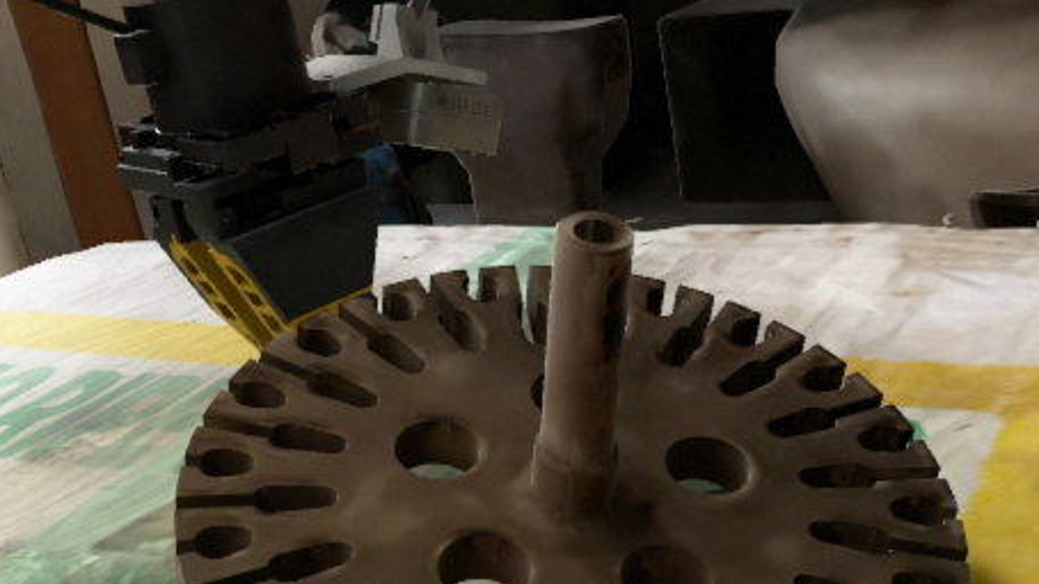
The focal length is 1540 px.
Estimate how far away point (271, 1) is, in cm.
53.1
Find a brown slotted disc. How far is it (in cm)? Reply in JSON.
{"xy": [328, 514], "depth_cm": 32.9}
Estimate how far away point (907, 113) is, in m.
0.798
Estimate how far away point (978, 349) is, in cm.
52.2
